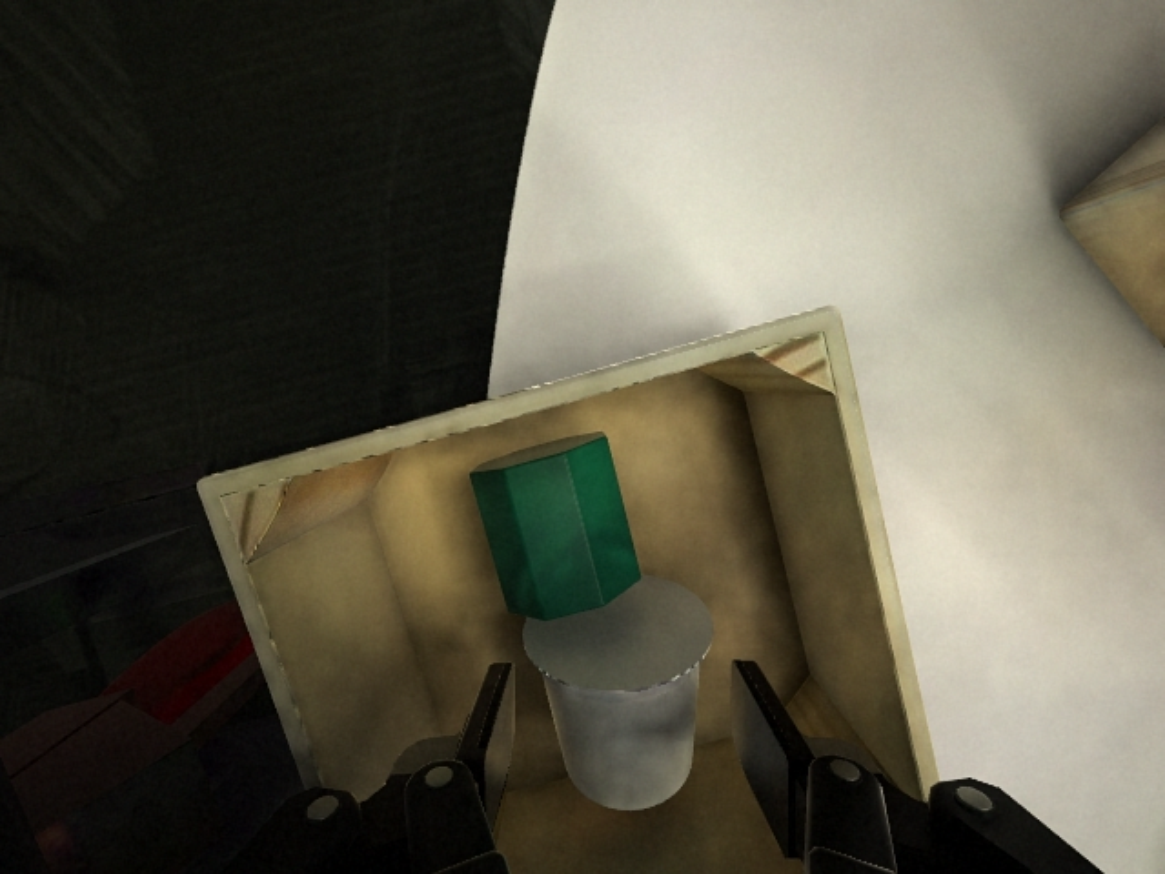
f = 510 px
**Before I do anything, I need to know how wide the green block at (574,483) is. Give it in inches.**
1.4

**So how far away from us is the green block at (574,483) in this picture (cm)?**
12.0

